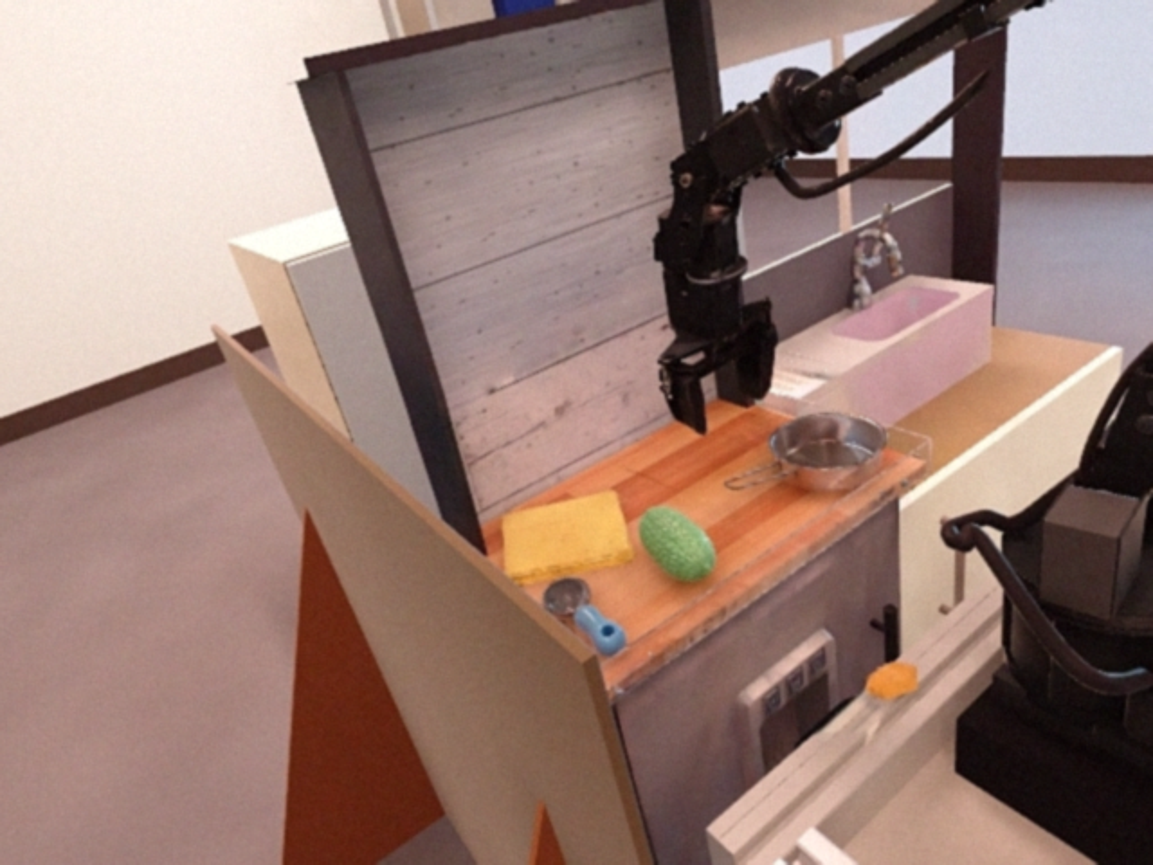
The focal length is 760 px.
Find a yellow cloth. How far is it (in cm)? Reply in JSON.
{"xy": [571, 530], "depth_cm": 66.2}
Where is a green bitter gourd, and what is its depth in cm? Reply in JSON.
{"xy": [672, 532], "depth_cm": 57.0}
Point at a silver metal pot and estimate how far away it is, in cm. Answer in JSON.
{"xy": [817, 465], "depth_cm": 68.1}
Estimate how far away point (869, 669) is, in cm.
73.7
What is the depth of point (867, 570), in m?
0.69
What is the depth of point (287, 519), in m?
1.89
